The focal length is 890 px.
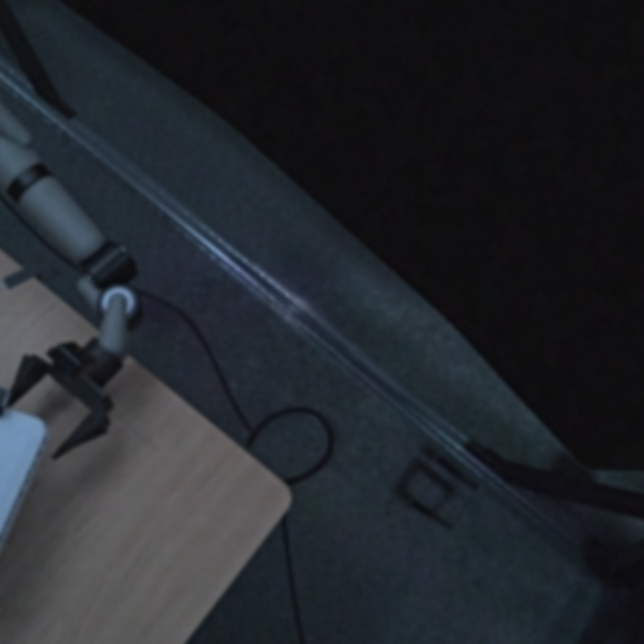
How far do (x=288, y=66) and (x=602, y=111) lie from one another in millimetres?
692

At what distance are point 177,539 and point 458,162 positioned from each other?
0.889 meters

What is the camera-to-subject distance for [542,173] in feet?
5.070

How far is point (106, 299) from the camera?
1.161 metres

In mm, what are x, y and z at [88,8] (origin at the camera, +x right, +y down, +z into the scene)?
(-571, -767, 2116)

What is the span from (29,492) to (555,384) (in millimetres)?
1123

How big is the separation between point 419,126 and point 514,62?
0.942 feet

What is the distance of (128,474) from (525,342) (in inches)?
37.63

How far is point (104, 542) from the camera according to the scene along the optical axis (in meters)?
1.159

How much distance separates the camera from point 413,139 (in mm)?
1716

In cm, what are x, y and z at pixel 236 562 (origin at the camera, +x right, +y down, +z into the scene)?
(-11.3, 31.8, 119.4)

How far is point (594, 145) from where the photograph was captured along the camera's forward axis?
1429mm

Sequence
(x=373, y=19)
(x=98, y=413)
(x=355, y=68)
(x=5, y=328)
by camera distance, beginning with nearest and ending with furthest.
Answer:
(x=98, y=413) → (x=5, y=328) → (x=373, y=19) → (x=355, y=68)

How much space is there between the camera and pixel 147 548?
117.0 centimetres

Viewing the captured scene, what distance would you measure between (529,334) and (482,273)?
0.517 ft

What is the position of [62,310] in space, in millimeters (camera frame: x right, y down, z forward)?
(-381, -16, 1292)

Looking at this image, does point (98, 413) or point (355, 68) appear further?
point (355, 68)

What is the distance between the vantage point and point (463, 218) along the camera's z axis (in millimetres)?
1766

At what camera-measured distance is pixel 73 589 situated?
1.123 m

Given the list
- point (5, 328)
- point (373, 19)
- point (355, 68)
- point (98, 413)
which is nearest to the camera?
point (98, 413)

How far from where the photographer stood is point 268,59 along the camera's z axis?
1832 mm

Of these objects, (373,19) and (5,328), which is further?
(373,19)
